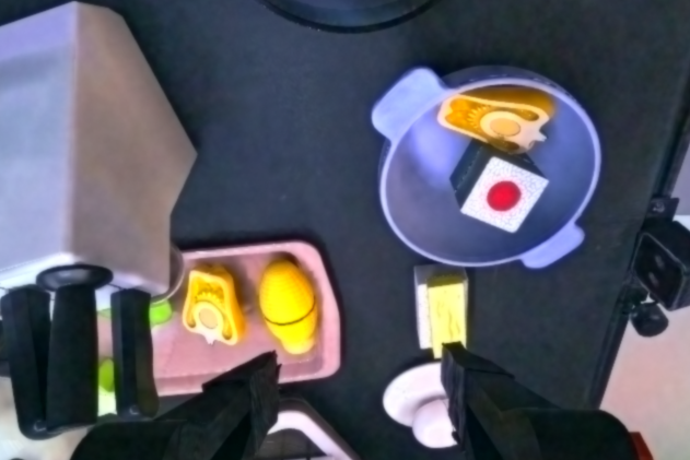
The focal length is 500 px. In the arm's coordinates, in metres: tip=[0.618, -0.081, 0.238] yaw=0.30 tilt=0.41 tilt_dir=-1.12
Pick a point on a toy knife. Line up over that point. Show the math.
Toy knife: at (142, 403)
Spot straight below the gripper: (349, 144)
Error right in the image ~ -0.088 m
Error up in the image ~ -0.035 m
Image right, in the arm's axes = (cos(yaw), sin(yaw)) = (cos(0.30), sin(0.30)) = (0.955, 0.296)
Image up, in the arm's axes = (-sin(yaw), cos(yaw)) = (-0.296, 0.955)
Move = error right * image right + error up * image up = -0.088 * (0.955, 0.296) + (-0.035) * (-0.296, 0.955) = (-0.074, -0.059) m
Goal = tip + move = (0.618, -0.081) + (-0.074, -0.059) = (0.544, -0.140) m
Length of the move = sqrt((-0.074)**2 + (-0.059)**2) = 0.095 m
Lined up before the move (within 0.02 m)? 0.095 >= 0.02, so no
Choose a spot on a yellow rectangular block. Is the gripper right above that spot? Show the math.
Yellow rectangular block: at (440, 298)
Spot straight below the gripper: (349, 144)
Error right in the image ~ 0.060 m
Error up in the image ~ -0.108 m
Image right, in the arm's axes = (cos(yaw), sin(yaw)) = (cos(0.30), sin(0.30)) = (0.955, 0.296)
Image up, in the arm's axes = (-sin(yaw), cos(yaw)) = (-0.296, 0.955)
Move = error right * image right + error up * image up = 0.060 * (0.955, 0.296) + (-0.108) * (-0.296, 0.955) = (0.089, -0.085) m
Goal = tip + move = (0.618, -0.081) + (0.089, -0.085) = (0.707, -0.166) m
Length of the move = sqrt(0.089**2 + (-0.085)**2) = 0.123 m
Lined up (within 0.02 m)? 0.123 >= 0.02, so no
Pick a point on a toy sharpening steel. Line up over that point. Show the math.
Toy sharpening steel: at (70, 299)
Spot straight below the gripper: (349, 144)
Error right in the image ~ -0.104 m
Error up in the image ~ 0.014 m (as if seen from straight overhead; perspective puts the point's pixel below the landing spot)
Image right, in the arm's axes = (cos(yaw), sin(yaw)) = (cos(0.30), sin(0.30)) = (0.955, 0.296)
Image up, in the arm's axes = (-sin(yaw), cos(yaw)) = (-0.296, 0.955)
Move = error right * image right + error up * image up = -0.104 * (0.955, 0.296) + 0.014 * (-0.296, 0.955) = (-0.103, -0.017) m
Goal = tip + move = (0.618, -0.081) + (-0.103, -0.017) = (0.515, -0.098) m
Length of the move = sqrt((-0.103)**2 + (-0.017)**2) = 0.104 m
Lined up before the move (within 0.02 m)? 0.104 >= 0.02, so no
